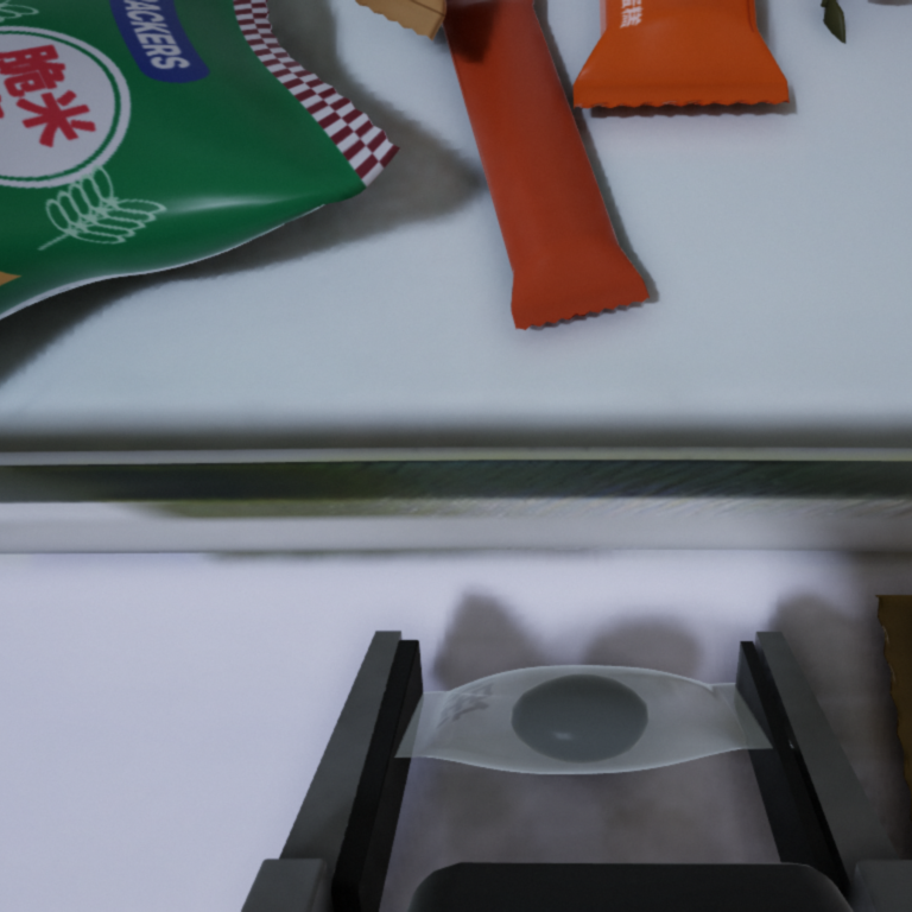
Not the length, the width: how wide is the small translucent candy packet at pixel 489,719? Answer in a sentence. The small translucent candy packet at pixel 489,719 is approximately 1.6 cm in width.
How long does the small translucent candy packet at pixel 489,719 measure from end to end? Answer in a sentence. Physically, the small translucent candy packet at pixel 489,719 is about 5.1 cm in length.
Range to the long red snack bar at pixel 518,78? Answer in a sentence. The long red snack bar at pixel 518,78 sits 20.0 cm from the camera.
